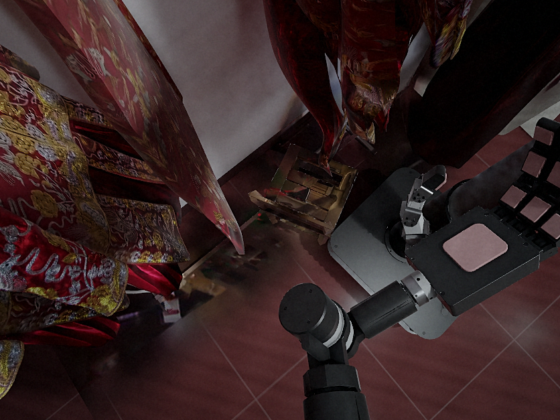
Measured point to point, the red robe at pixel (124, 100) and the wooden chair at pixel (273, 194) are 101.5 centimetres apart.
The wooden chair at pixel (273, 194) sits 150.3 centimetres from the camera.
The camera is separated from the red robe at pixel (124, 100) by 51.6 centimetres.
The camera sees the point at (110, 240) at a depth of 62.2 centimetres.
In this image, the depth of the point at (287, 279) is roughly 178.2 centimetres.
